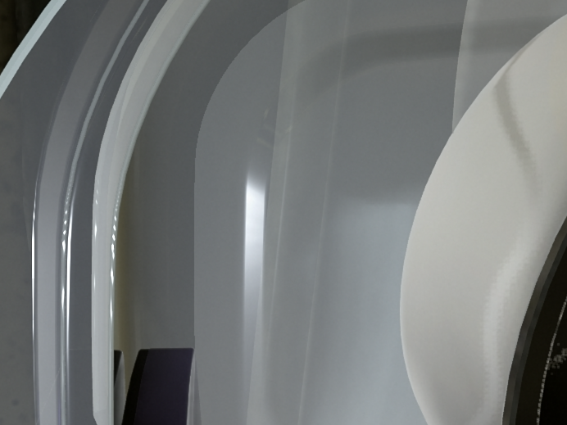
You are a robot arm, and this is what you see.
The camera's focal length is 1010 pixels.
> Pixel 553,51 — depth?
5.8 inches
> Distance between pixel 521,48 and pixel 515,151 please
0.9 inches
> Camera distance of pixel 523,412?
4.8 inches
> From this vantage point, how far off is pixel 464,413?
5.6 inches
